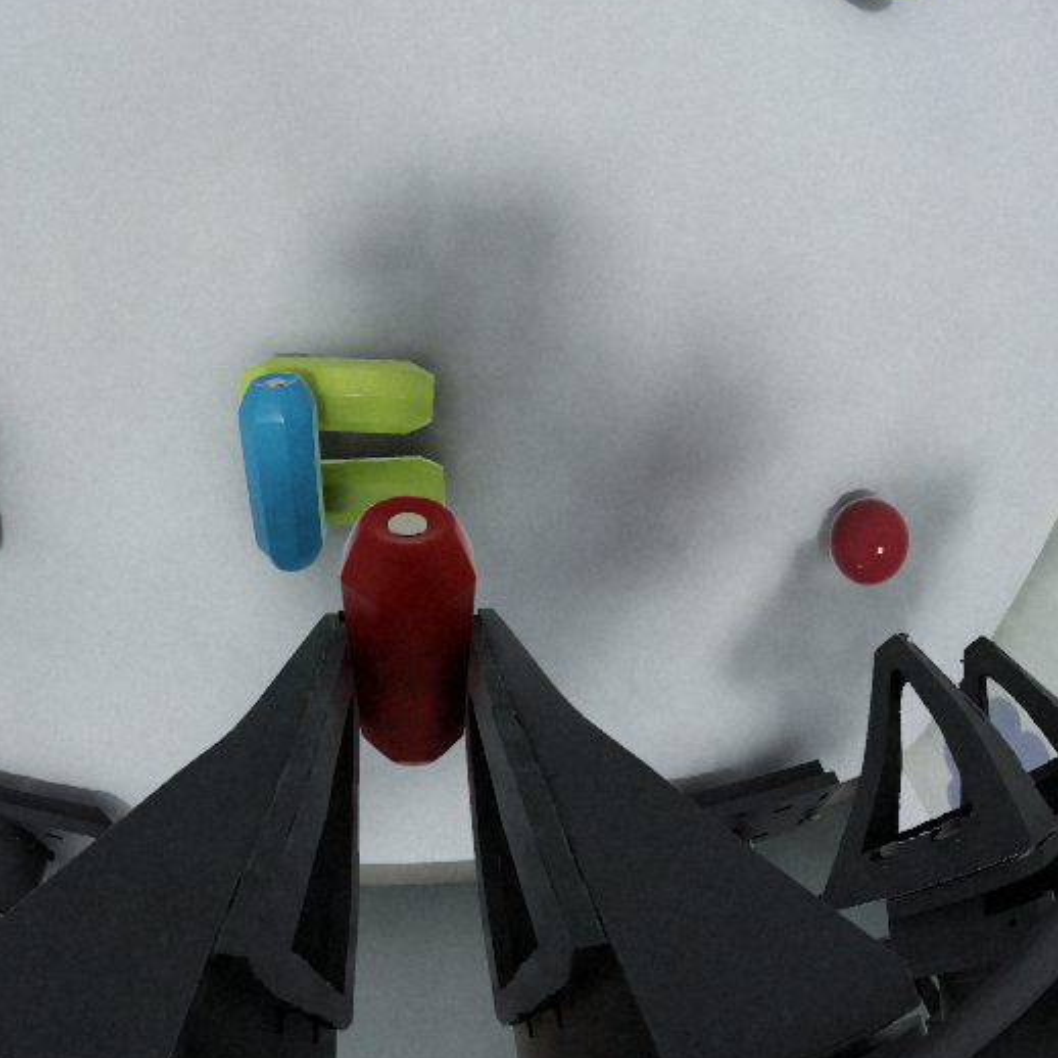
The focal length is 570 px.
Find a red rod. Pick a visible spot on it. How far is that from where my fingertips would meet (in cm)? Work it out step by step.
Where the fingertips would meet: pixel (410, 639), depth ~ 9.5 cm
Red rod: pixel (395, 658), depth ~ 7.6 cm
Forward = object depth - fingertip depth = 7.6 - 9.5 = -1.9 cm
Right of the fingertips ~ 0.0 cm
Down from the fingertips ~ -0.2 cm
Distance = sqrt(forward**2 + right**2 + down**2) = sqrt((-1.9)**2 + 0.0**2 + (-0.2)**2) = 1.9 cm
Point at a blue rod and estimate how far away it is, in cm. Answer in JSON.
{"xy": [284, 409], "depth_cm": 12.4}
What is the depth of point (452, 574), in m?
0.073
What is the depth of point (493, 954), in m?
0.063
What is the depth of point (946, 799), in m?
0.331
